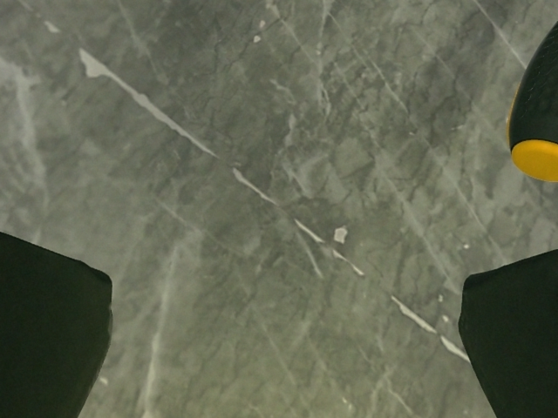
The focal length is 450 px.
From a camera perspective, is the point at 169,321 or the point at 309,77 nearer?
the point at 169,321

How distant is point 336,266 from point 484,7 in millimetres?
177

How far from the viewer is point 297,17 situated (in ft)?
0.842

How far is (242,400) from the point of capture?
0.636 feet

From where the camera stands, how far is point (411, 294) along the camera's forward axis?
0.682 feet

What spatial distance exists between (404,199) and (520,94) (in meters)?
0.090

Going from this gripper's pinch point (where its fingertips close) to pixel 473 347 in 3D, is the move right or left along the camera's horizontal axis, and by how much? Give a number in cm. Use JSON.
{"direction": "right", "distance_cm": 2.9}

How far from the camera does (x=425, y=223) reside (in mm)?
219

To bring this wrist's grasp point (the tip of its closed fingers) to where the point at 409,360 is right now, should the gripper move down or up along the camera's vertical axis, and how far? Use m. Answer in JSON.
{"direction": "down", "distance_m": 0.059}

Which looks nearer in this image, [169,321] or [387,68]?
[169,321]

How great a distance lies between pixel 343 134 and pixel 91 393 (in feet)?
0.560

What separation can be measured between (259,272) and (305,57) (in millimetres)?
123

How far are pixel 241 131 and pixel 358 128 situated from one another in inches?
2.42

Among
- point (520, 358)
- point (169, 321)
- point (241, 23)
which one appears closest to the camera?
point (520, 358)

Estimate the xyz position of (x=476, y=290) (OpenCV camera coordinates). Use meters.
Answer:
(0.030, 0.013, 0.068)

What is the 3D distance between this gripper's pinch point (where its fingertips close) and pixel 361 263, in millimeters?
147

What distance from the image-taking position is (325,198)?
223 mm

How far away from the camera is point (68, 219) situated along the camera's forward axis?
0.219 metres

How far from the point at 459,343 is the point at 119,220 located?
17.0 centimetres

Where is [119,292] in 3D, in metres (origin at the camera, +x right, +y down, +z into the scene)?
(-0.074, 0.039, 0.208)

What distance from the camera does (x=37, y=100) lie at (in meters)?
0.240

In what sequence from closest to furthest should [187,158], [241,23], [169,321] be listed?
[169,321] < [187,158] < [241,23]

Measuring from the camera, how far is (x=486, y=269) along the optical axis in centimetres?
21.1

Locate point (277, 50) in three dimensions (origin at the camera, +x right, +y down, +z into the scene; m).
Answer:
(-0.001, -0.089, 0.250)

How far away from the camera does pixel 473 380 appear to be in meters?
0.196

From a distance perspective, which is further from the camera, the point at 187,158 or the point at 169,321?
the point at 187,158

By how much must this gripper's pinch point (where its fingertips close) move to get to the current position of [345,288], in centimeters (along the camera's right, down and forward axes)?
(3.0, 2.9, 13.8)
